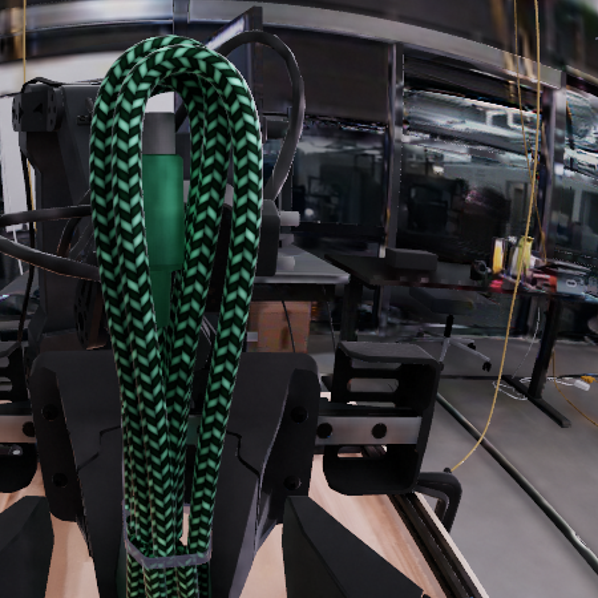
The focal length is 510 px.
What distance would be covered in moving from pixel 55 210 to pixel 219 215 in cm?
18.1

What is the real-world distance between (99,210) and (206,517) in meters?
0.050

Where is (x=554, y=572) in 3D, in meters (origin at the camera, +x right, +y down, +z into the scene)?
(0.974, 0.891, 1.479)

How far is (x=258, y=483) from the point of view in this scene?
11.5cm

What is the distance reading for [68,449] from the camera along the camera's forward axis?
0.449 feet

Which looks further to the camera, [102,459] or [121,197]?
[102,459]

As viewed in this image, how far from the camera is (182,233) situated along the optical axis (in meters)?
0.072

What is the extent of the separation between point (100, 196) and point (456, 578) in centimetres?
42.9

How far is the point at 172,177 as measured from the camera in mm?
69

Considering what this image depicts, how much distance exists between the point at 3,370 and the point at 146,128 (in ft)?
0.435

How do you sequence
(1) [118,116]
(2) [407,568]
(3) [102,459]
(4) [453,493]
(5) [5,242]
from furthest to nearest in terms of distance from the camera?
(4) [453,493] > (2) [407,568] > (5) [5,242] > (3) [102,459] > (1) [118,116]

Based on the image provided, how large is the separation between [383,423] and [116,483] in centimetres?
9.7

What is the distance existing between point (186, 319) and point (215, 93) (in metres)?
0.032

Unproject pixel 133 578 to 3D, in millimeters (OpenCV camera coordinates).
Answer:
(-28, 49, 76)

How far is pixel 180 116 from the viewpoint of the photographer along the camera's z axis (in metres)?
0.233

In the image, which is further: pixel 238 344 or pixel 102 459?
pixel 102 459

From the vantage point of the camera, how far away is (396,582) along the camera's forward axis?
0.056m

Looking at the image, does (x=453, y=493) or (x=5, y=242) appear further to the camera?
(x=453, y=493)

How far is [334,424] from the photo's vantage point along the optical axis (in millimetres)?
166

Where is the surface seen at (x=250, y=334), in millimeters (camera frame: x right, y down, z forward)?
(-22, 16, 226)

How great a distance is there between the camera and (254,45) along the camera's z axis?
880mm

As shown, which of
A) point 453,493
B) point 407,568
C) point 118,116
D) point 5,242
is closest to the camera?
point 118,116

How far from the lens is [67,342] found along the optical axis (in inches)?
18.70
